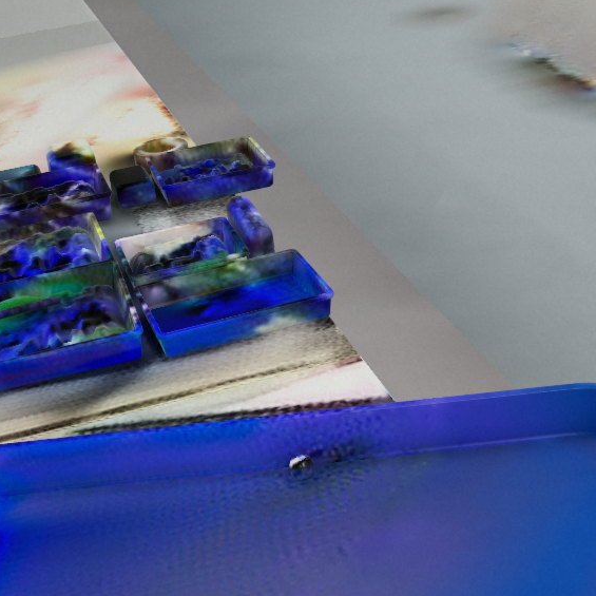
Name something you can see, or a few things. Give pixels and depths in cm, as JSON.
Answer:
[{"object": "empty blue box", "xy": [211, 315], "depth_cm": 94.1}, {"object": "blue crate", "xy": [8, 370], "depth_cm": 86.8}]

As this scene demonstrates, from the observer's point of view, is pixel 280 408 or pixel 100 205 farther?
pixel 100 205

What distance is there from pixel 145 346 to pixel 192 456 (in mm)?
188

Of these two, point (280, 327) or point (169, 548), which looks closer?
point (169, 548)

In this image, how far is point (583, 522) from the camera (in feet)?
2.171

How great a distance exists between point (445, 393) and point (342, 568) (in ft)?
5.298

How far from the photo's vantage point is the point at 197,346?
35.17 inches

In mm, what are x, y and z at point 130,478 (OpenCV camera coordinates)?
(-103, 110, 746)

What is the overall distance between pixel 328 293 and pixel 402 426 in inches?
7.60

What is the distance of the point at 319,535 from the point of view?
67.8cm

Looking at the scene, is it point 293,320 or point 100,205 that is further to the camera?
point 100,205

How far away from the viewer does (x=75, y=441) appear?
74.2 cm

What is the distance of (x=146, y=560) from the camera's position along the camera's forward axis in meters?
0.675

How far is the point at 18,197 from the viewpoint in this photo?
1179 mm

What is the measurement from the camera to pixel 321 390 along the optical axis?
826 mm

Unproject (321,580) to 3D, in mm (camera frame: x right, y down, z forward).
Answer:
(12, 149, 642)

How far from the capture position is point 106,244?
1.049 metres

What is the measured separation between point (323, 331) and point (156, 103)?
2.198 feet
